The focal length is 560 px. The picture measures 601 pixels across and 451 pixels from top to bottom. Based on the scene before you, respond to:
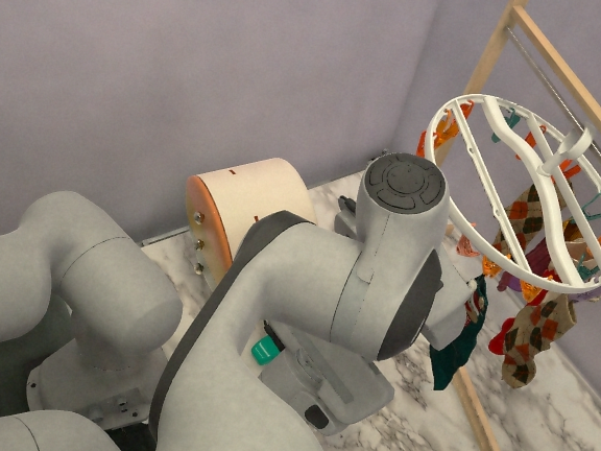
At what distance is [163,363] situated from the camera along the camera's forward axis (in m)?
0.99

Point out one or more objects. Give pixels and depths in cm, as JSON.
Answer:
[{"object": "argyle sock", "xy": [539, 323], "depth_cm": 83.8}, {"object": "white oval hanger", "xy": [566, 264], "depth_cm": 71.2}, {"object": "wooden stand", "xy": [496, 47], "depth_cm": 85.4}]

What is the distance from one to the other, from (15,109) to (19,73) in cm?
6.2

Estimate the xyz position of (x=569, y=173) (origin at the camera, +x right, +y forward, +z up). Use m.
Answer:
(0.447, 0.917, 0.086)

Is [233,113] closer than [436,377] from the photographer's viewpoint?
No

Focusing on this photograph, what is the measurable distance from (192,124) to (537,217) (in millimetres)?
653

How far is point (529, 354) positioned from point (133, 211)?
78.2cm

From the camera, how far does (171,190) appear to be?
1.16 m

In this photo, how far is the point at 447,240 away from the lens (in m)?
1.29

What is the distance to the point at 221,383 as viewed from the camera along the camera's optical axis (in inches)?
13.55

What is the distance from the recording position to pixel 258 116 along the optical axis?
112.4 cm

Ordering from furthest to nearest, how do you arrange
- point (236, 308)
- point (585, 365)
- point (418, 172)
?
point (585, 365) → point (418, 172) → point (236, 308)

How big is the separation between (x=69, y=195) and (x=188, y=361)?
45.8 centimetres

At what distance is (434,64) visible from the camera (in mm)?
1212

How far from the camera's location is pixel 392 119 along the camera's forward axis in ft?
4.49

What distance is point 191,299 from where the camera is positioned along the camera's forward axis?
3.632ft

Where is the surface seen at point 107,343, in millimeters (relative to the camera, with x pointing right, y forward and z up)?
(-228, 682, -141)

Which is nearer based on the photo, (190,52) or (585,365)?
(190,52)
